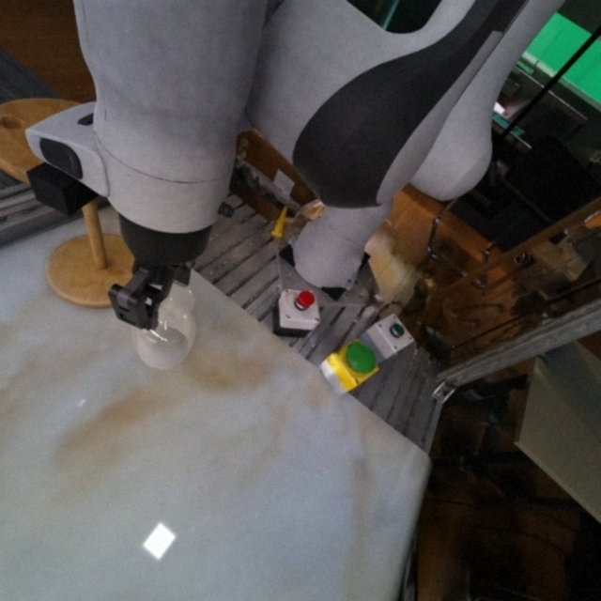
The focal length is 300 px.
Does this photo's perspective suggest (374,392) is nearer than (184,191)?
No

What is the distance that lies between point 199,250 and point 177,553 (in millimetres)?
381

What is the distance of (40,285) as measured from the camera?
1.575 ft

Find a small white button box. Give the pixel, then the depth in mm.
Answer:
(389, 330), 615 mm

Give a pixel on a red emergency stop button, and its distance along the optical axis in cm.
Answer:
(293,311), 55.6 cm

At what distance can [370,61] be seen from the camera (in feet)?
0.524

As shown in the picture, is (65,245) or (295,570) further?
(65,245)

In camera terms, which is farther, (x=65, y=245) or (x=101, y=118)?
(x=65, y=245)

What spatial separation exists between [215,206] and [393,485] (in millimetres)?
538

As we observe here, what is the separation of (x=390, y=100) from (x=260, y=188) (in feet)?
3.620

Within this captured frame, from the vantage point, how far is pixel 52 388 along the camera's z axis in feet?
1.363

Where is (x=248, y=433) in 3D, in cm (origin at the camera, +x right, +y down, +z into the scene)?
(-8.3, 21.2, 47.9)

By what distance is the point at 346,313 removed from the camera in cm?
69.7

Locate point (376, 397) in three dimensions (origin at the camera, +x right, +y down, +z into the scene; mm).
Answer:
(156, 200, 618)

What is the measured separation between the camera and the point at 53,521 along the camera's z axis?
1.147 ft

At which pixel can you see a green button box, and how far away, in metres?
(341,377), 0.546 metres

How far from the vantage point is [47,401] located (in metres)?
0.406

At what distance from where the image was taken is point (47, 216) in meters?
0.518

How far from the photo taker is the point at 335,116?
16.4 cm

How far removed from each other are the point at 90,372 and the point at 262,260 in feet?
1.259
